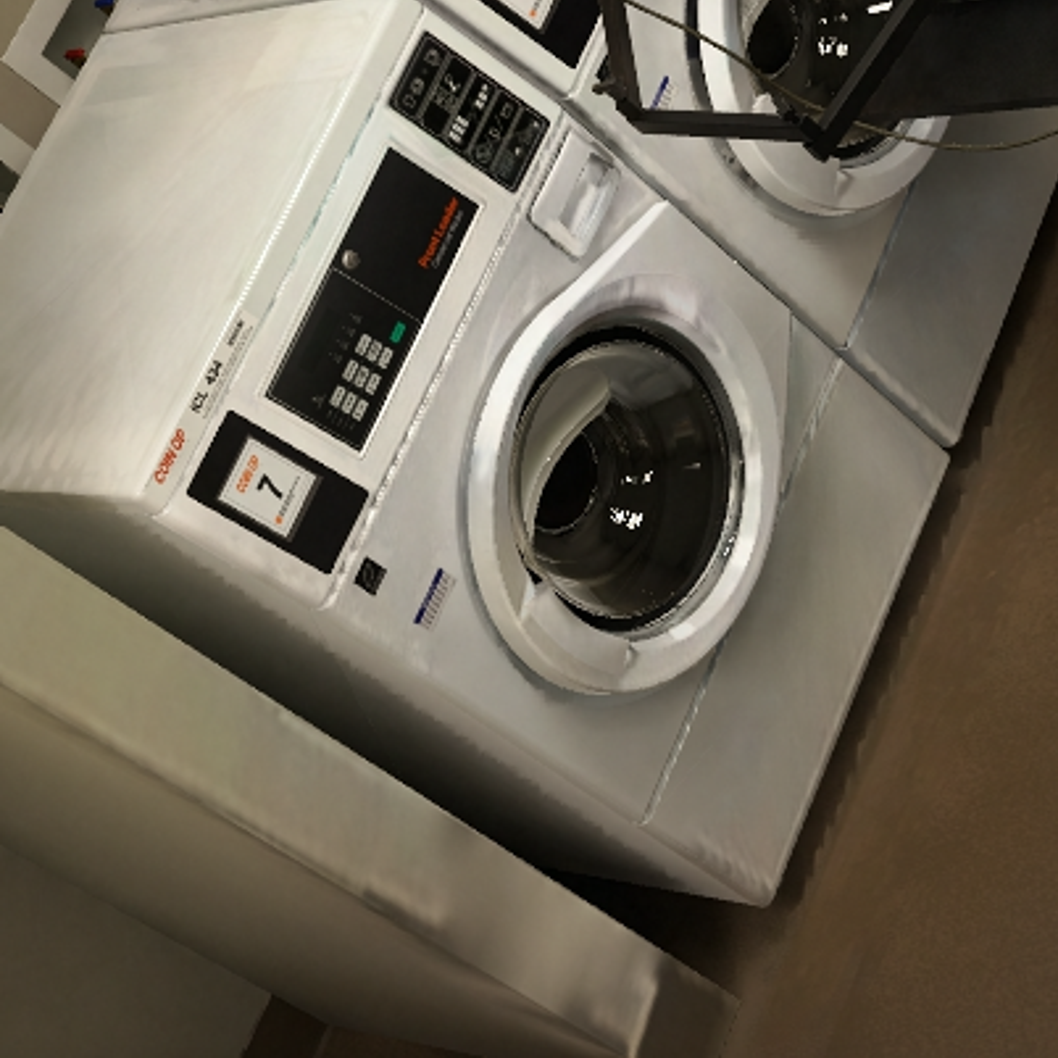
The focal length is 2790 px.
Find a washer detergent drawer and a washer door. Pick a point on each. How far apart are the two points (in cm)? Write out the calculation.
Washer detergent drawer: pixel (598, 177), depth ≈ 339.2 cm
Washer door: pixel (601, 493), depth ≈ 356.7 cm
Difference in the image plane ≈ 38.9 cm
Depth difference = 356.7 - 339.2 = 17.5 cm
Straight-line distance = √(difference in the image plane² + depth difference²) = √(38.9² + 17.5²) = 42.7 cm
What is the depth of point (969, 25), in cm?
317.0
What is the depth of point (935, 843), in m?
3.588
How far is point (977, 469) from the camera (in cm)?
391.4
